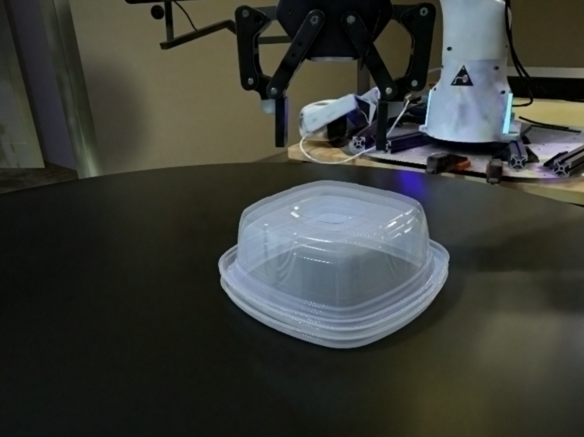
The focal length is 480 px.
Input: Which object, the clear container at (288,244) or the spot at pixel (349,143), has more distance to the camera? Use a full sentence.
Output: Between the clear container at (288,244) and the spot at pixel (349,143), the greater distance from the camera belongs to the spot at pixel (349,143).
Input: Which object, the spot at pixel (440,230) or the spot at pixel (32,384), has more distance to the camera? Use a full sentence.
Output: Between the spot at pixel (440,230) and the spot at pixel (32,384), the greater distance from the camera belongs to the spot at pixel (440,230).
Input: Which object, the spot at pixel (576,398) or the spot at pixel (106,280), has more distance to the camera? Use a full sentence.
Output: Between the spot at pixel (576,398) and the spot at pixel (106,280), the greater distance from the camera belongs to the spot at pixel (106,280).
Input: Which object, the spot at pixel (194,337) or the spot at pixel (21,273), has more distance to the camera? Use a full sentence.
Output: Between the spot at pixel (194,337) and the spot at pixel (21,273), the greater distance from the camera belongs to the spot at pixel (21,273).
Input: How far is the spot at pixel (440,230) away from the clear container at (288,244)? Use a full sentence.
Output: The Euclidean distance from the spot at pixel (440,230) to the clear container at (288,244) measures 24.0 centimetres.
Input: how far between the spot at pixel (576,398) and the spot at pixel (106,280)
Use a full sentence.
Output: The distance separating the spot at pixel (576,398) and the spot at pixel (106,280) is roughly 39.2 centimetres.
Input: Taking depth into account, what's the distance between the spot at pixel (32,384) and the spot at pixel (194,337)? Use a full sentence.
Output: The distance separating the spot at pixel (32,384) and the spot at pixel (194,337) is roughly 11.2 centimetres.
